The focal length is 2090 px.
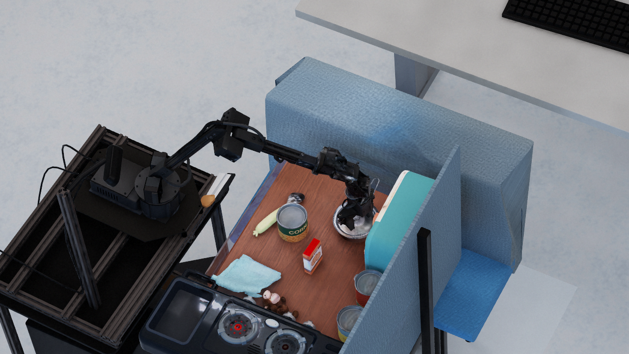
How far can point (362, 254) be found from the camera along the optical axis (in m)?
4.48

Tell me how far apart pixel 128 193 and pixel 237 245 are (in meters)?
0.26

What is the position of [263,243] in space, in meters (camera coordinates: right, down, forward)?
(-0.111, 0.143, 4.518)

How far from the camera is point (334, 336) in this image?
4.37 metres

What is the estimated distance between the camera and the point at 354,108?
181.10 inches

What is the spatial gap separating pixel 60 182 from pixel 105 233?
0.16m

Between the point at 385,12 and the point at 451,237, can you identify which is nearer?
the point at 451,237

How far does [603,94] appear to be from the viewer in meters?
4.65

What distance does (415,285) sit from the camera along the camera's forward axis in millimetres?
4322

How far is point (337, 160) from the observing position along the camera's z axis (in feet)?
14.21

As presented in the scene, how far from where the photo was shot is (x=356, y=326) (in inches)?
158.37

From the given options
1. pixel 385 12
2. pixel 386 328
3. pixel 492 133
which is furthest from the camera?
pixel 385 12

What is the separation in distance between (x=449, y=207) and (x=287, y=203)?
372 millimetres

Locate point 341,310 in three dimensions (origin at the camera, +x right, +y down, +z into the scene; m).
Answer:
(0.056, 0.278, 4.343)

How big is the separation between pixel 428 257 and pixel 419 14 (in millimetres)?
781

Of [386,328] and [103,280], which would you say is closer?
[386,328]

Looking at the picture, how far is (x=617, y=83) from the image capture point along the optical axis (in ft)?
15.30
